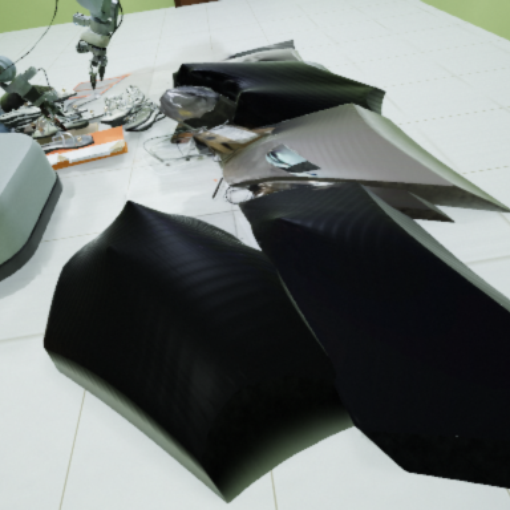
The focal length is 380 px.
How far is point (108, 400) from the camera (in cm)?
82.9
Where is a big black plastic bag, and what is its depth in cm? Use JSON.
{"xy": [256, 102], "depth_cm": 162.0}
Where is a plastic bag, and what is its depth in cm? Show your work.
Position in the image: (214, 113)
Edge pixels: (158, 108), (236, 108)
Size in pixels = 236 − 158 = 78 px
True size ≈ 33.9 cm
Depth = focal length × true size ÷ size in pixels = 380 × 33.9 ÷ 78 = 165.2 cm
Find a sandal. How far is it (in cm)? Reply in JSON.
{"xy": [12, 114], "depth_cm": 181.4}
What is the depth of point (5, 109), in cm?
202.5
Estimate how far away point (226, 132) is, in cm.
158.8
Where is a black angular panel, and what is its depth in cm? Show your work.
Position in the image: (150, 296)
Edge pixels: (141, 431), (273, 263)
Size in pixels = √((273 − 141)² + (431 − 263)²) = 214 px
True size ≈ 49.4 cm
Depth = focal length × true size ÷ size in pixels = 380 × 49.4 ÷ 214 = 87.7 cm
